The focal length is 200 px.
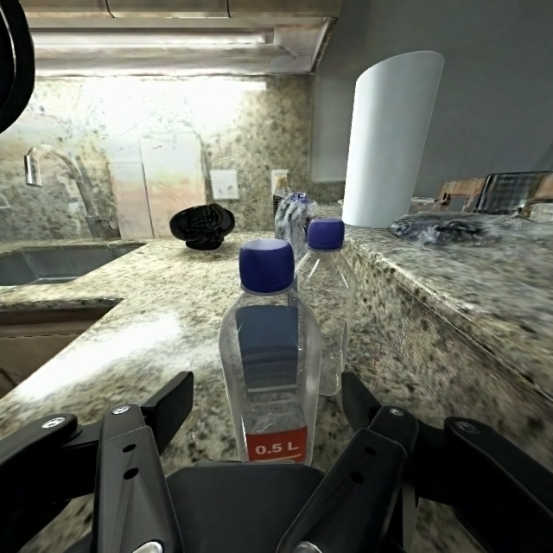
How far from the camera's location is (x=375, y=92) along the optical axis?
0.367 metres

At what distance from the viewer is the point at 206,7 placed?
0.466 metres

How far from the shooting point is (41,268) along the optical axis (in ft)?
2.861

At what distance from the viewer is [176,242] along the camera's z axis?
84.3 centimetres

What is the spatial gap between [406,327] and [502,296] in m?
0.095

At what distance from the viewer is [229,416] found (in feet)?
0.661

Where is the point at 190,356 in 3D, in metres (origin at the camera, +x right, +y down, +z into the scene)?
(-0.117, 0.109, 0.274)

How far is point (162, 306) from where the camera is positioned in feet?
1.286

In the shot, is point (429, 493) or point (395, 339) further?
point (395, 339)

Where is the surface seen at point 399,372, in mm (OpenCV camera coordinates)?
(149, 116, 243)

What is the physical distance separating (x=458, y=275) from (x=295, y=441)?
9.12 inches

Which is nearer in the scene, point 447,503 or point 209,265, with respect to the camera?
point 447,503

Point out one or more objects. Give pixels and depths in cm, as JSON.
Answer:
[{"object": "blue capped bottle", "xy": [260, 359], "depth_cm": 10.1}, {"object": "cutting board", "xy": [174, 188], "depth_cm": 84.6}, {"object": "white paper towel roll", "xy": [399, 145], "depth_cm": 37.9}, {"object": "rectangular board", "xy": [134, 186], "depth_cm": 84.7}, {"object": "plastic wrap", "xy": [490, 241], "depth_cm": 22.5}, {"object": "black pan", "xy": [205, 222], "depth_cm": 62.4}]

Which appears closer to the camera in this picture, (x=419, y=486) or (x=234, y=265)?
(x=419, y=486)

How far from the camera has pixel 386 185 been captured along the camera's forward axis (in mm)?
410

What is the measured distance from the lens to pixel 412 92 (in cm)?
34.5

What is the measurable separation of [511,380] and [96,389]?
39.0 centimetres

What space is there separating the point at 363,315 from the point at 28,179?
103.0 cm
